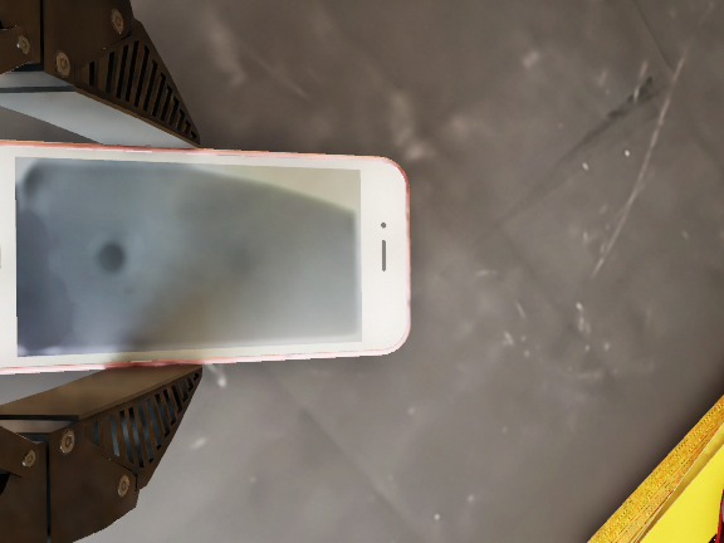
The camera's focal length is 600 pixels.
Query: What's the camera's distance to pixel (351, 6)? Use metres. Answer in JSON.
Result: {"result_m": 0.243}
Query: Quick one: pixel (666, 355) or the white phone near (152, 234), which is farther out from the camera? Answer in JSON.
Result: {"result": "pixel (666, 355)"}
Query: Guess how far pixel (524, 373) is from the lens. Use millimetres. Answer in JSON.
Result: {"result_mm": 263}
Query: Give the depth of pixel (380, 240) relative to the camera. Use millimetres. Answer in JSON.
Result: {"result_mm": 208}
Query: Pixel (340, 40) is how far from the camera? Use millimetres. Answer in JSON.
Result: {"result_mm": 242}
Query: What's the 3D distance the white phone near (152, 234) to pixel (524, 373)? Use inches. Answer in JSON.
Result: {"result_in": 6.5}
